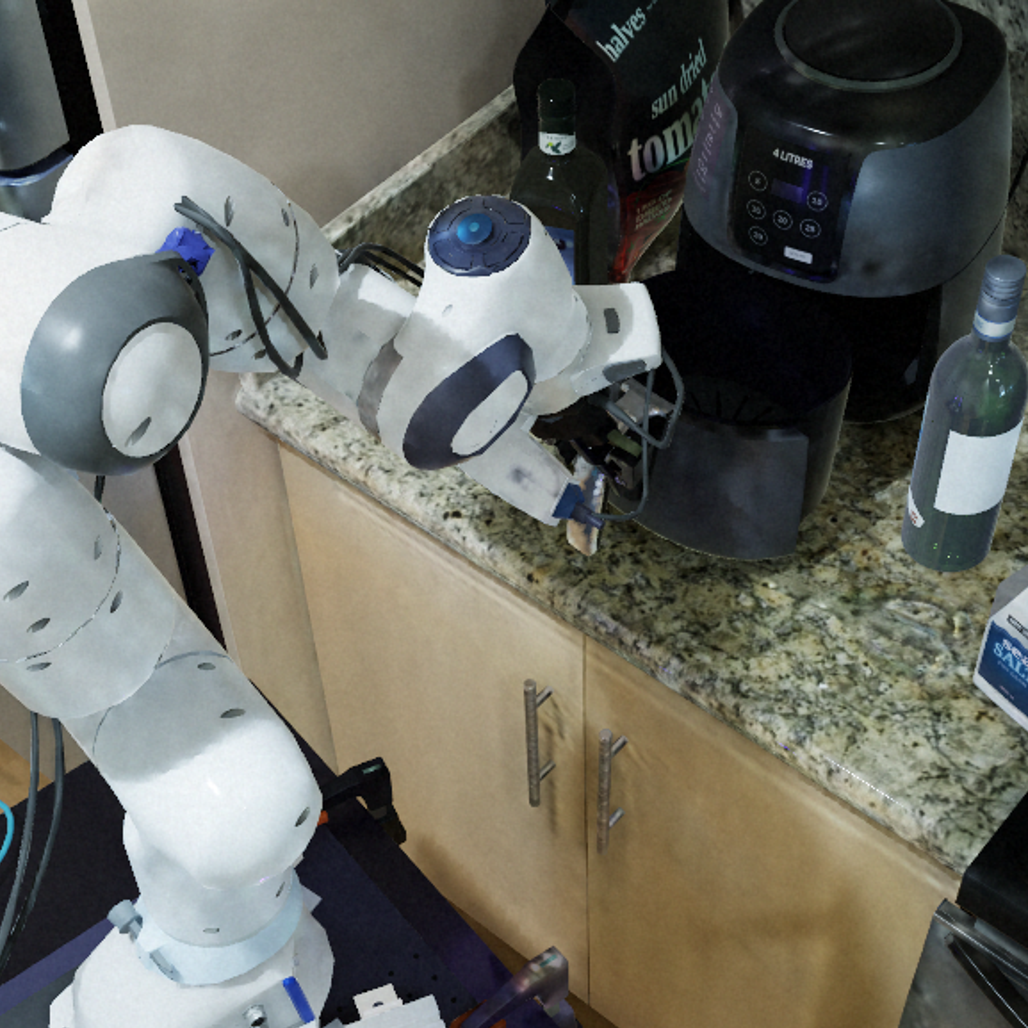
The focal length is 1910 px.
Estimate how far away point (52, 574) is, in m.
0.994
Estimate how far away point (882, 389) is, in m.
1.730
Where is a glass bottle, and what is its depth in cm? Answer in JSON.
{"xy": [979, 419], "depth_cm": 147.6}
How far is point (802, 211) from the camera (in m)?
1.549
